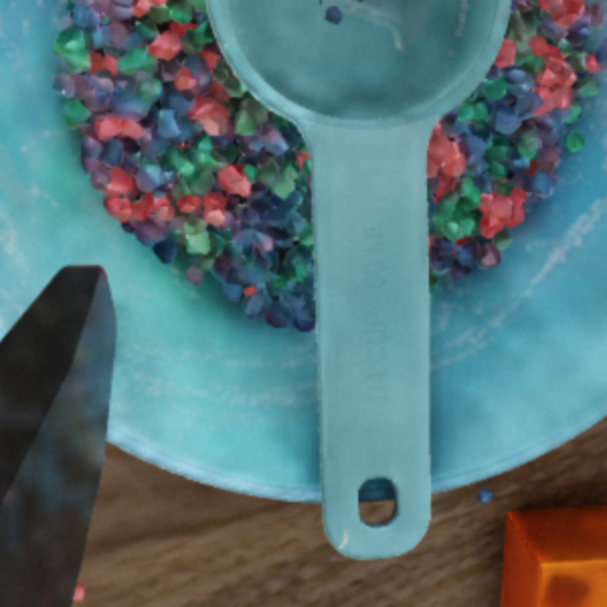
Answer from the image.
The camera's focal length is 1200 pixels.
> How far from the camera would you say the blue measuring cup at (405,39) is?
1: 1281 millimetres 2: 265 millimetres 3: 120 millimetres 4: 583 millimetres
2
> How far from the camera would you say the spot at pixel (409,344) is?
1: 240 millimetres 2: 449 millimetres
1
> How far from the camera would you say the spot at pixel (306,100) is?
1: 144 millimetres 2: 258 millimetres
2
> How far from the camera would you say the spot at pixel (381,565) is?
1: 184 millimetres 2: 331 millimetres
2
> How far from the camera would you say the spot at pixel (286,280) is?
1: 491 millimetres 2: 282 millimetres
2
